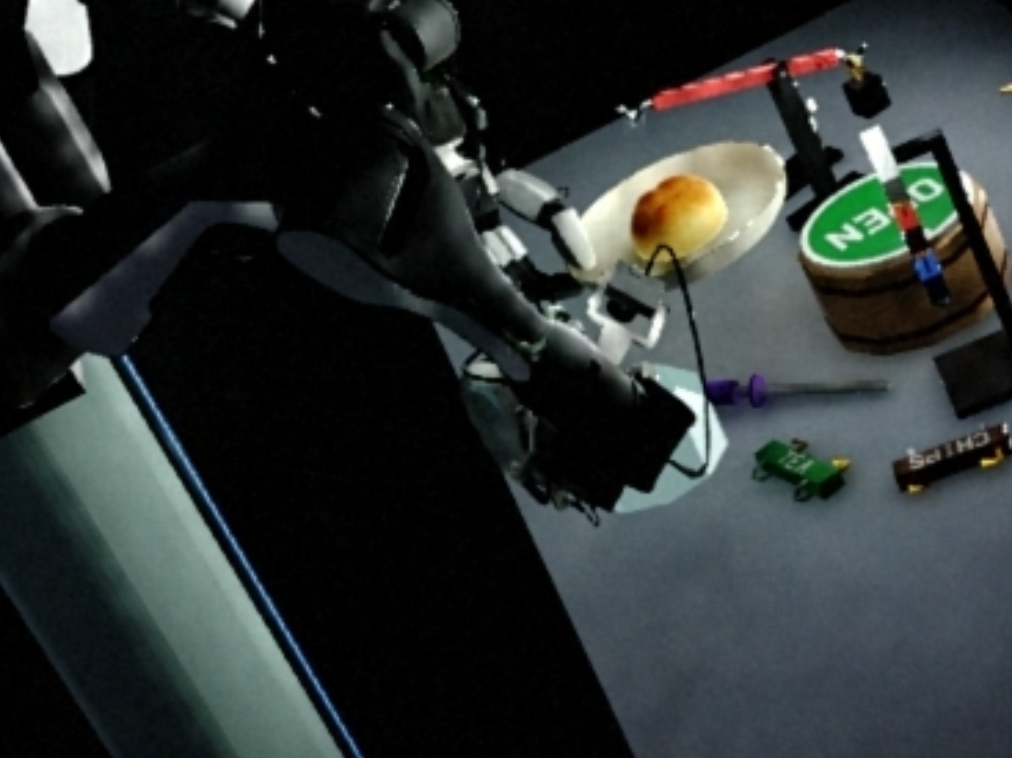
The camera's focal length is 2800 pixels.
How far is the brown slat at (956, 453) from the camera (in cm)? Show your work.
Real span ≈ 8.6 cm
Edge pixels: (893, 476), (1008, 436)
Span in pixels = √((1008 - 893)² + (476 - 436)²) = 122 px
Distance = focal length × real span / span in pixels = 2800 × 8.6 / 122 = 197.4 cm
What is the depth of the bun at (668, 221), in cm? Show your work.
Real span ≈ 7.9 cm
Edge pixels: (634, 245), (716, 190)
Span in pixels = √((716 - 634)² + (245 - 190)²) = 99 px
Distance = focal length × real span / span in pixels = 2800 × 7.9 / 99 = 223.4 cm
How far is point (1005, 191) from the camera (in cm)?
228.5
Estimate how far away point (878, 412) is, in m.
2.094
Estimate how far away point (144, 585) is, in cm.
203.1
